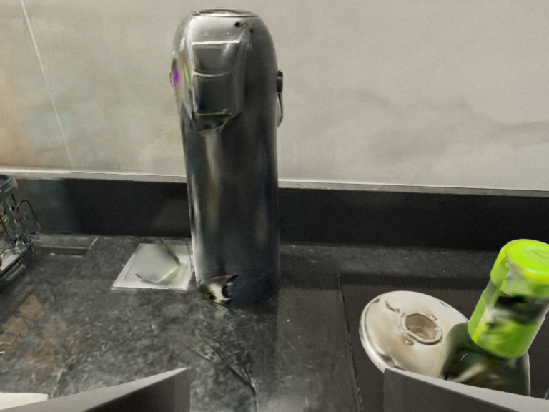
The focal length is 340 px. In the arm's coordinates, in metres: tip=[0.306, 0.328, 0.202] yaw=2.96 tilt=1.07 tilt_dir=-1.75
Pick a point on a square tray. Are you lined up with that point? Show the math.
Square tray: at (171, 272)
Spot straight below the gripper: below the image
Gap right in the image ≈ -0.146 m
Gap up in the image ≈ 0.295 m
Image right, in the arm's axes = (cos(yaw), sin(yaw)) = (cos(2.96), sin(2.96)) = (-0.984, 0.181)
Image up, in the arm's axes = (-sin(yaw), cos(yaw)) = (-0.181, -0.984)
Move = gap right × image right + gap up × image up = -0.146 × (-0.984, 0.181) + 0.295 × (-0.181, -0.984) = (0.090, -0.317) m
Goal = tip + move = (0.306, 0.328) + (0.090, -0.317) = (0.396, 0.011) m
Distance to move = √(0.090² + (-0.317)²) = 0.330 m
Lined up (within 0.02 m)? 0.330 ≥ 0.02, so no
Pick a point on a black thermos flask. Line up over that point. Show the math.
Black thermos flask: at (226, 230)
Spot straight below the gripper: below the image
Gap right in the image ≈ -0.055 m
Gap up in the image ≈ 0.246 m
Image right, in the arm's axes = (cos(yaw), sin(yaw)) = (cos(2.96), sin(2.96)) = (-0.984, 0.181)
Image up, in the arm's axes = (-sin(yaw), cos(yaw)) = (-0.181, -0.984)
Move = gap right × image right + gap up × image up = -0.055 × (-0.984, 0.181) + 0.246 × (-0.181, -0.984) = (0.010, -0.252) m
Goal = tip + move = (0.306, 0.328) + (0.010, -0.252) = (0.316, 0.076) m
Distance to move = √(0.010² + (-0.252)²) = 0.252 m
Lined up before the move (within 0.02 m)? 0.252 ≥ 0.02, so no
